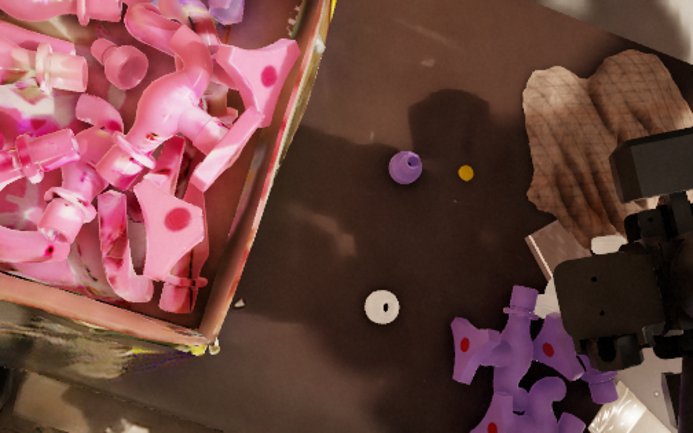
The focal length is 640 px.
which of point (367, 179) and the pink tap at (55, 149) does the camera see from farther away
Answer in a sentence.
Point (367, 179) is deeper.
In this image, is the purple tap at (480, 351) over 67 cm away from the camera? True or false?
False.
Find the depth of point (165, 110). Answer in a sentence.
The camera is 32.8 cm from point (165, 110).
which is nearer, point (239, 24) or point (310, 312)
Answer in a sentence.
Point (239, 24) is the nearer one.
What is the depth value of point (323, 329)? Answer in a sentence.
I'd estimate 47.6 cm.
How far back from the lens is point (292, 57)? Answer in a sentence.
I'd say 34.1 cm.
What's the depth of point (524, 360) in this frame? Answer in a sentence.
The depth is 46.8 cm.
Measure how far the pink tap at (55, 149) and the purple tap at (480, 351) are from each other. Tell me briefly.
About 30.2 cm.
